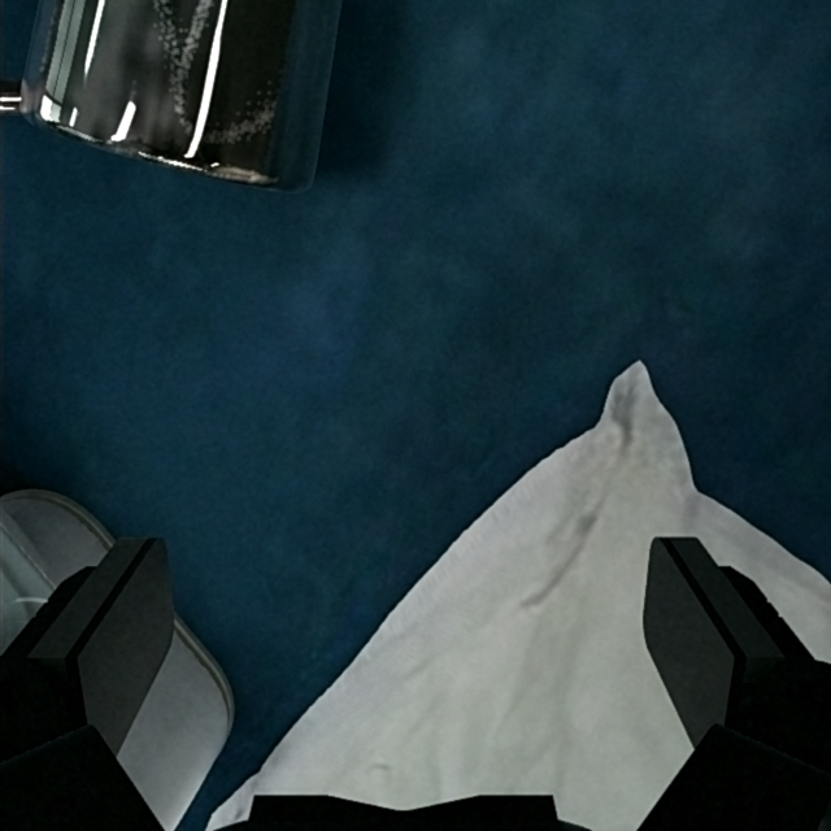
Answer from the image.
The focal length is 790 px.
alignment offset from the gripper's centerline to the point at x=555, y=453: Right by 4.5 cm / down by 1.7 cm.
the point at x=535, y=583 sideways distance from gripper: Right by 4.1 cm.
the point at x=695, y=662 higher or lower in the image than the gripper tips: Lower.
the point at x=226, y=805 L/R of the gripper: Left.
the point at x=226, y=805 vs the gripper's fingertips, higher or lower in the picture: Lower.
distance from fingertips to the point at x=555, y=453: 11.2 cm.
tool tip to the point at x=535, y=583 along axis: 10.2 cm.
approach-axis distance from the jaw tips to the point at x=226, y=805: 12.0 cm.
